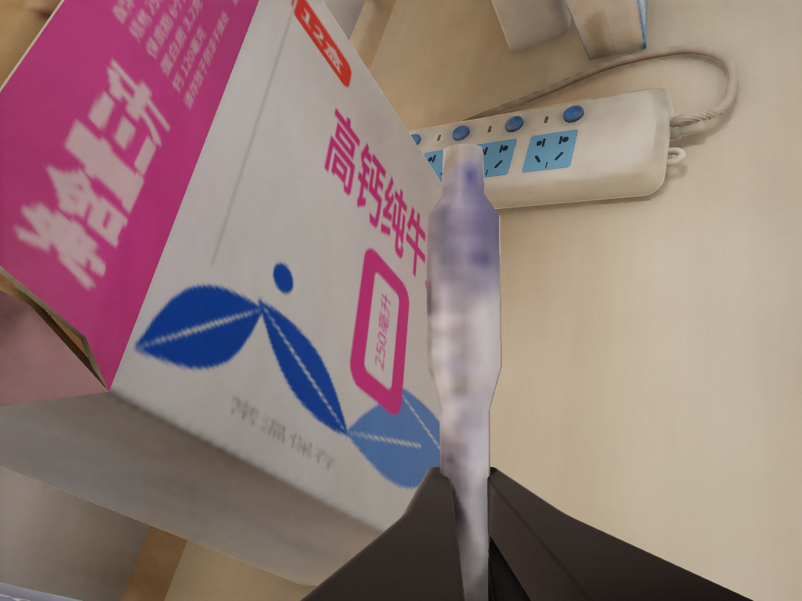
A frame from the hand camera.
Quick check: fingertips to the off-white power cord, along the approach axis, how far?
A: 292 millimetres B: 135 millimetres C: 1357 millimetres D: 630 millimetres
A
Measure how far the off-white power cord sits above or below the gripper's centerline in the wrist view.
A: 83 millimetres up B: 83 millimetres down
A
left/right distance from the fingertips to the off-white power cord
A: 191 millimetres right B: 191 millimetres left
A
